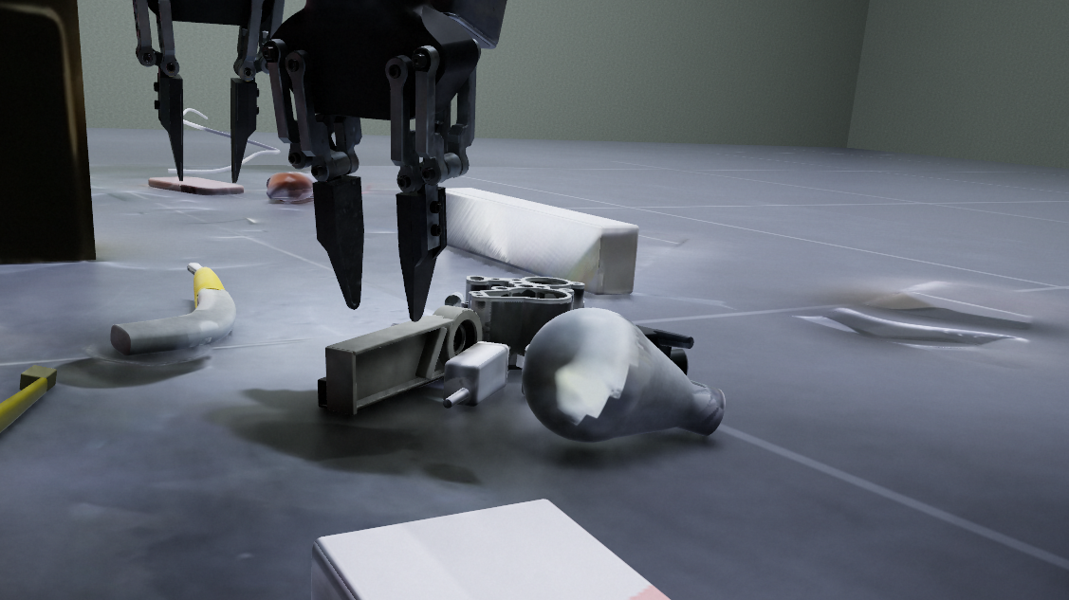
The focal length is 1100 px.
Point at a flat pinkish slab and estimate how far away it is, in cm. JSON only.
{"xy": [209, 186], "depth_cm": 135.2}
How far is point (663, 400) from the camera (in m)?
0.460
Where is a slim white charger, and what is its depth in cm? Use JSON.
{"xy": [491, 359], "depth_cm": 52.3}
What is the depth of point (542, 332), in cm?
45.9
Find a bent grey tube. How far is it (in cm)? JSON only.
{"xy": [208, 296], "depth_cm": 65.1}
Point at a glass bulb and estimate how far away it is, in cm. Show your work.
Pixel: (609, 373)
Edge pixels: (619, 313), (626, 435)
Apparent size = √((626 − 619)² + (435 − 313)²) = 122 px
Real size ≈ 5.1 cm
Depth = focal length × real size ÷ apparent size = 1100 × 5.1 ÷ 122 = 46.0 cm
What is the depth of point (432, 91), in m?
0.433
